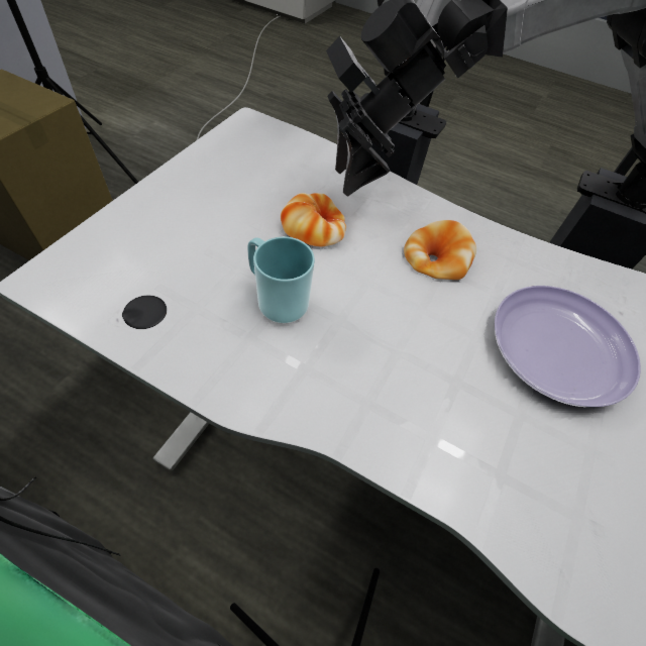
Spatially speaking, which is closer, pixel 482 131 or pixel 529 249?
pixel 529 249

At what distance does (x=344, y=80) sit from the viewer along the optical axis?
0.54 m

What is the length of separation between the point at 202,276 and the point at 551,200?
1864mm

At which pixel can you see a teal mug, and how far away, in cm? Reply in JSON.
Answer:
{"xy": [270, 262], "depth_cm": 60.1}

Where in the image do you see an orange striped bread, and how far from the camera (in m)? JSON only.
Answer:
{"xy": [304, 217], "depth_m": 0.686}

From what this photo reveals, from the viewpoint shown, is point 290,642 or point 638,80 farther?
point 290,642

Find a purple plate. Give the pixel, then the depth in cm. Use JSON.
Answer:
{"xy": [535, 343], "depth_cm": 62.6}

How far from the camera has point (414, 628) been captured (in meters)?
1.00

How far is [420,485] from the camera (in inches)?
19.67

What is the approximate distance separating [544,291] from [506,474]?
29.5 centimetres

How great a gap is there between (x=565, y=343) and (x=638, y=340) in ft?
0.39

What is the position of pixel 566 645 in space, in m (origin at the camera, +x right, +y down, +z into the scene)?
(0.561, 0.742, 1.007)

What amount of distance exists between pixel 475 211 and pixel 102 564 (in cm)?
178.3

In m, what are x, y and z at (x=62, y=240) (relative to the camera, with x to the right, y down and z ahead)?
(-0.400, -0.126, 0.671)

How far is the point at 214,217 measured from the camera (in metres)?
0.73

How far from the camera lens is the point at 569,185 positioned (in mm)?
2061

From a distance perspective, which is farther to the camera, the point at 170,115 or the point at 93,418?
the point at 170,115

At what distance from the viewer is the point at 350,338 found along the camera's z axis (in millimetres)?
609

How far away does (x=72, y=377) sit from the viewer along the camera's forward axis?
1293mm

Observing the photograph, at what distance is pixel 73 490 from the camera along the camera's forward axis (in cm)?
111.4
